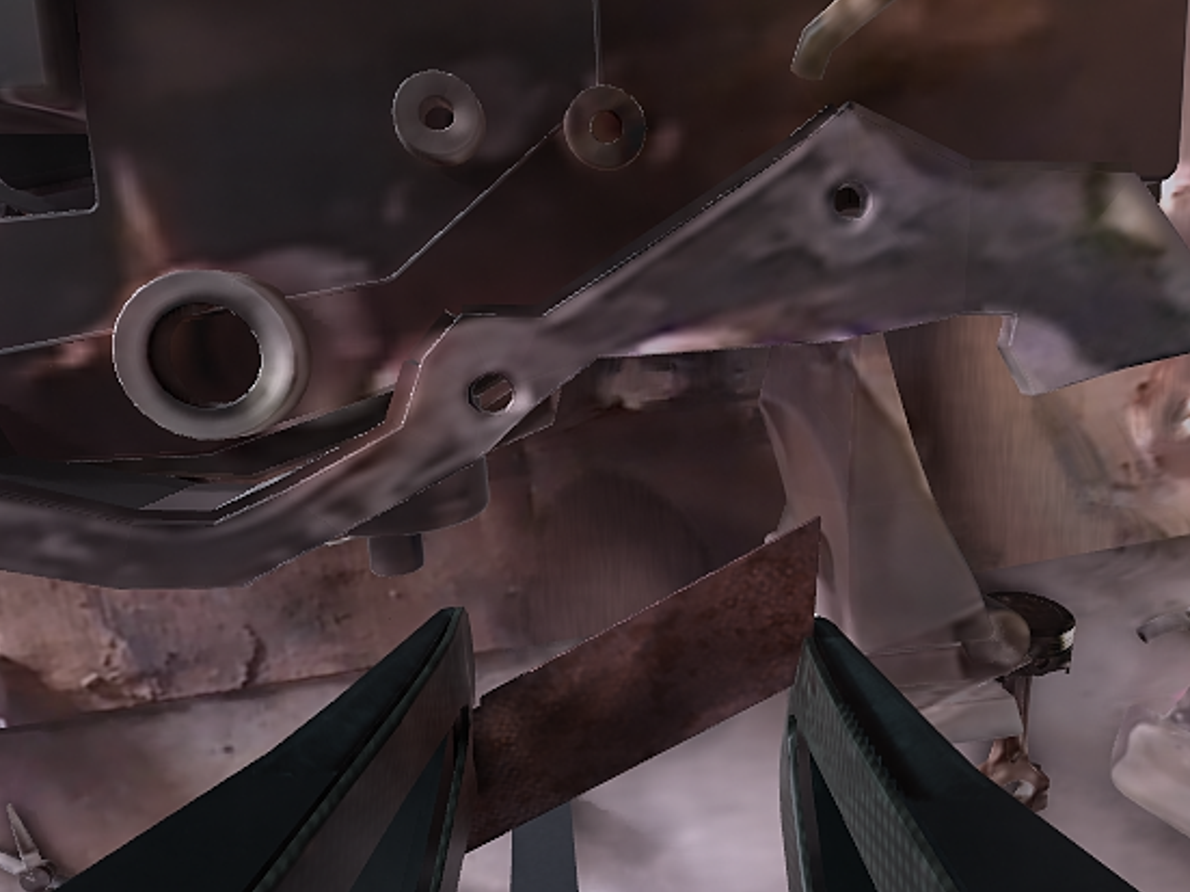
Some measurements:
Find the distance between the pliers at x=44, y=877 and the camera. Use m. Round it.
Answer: about 0.52 m
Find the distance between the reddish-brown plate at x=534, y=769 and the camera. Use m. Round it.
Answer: about 0.10 m
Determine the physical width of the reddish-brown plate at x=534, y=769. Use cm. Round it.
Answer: about 2 cm
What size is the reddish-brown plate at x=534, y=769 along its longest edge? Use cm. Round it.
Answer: about 5 cm
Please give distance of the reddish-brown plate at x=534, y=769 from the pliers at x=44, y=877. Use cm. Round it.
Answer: about 64 cm
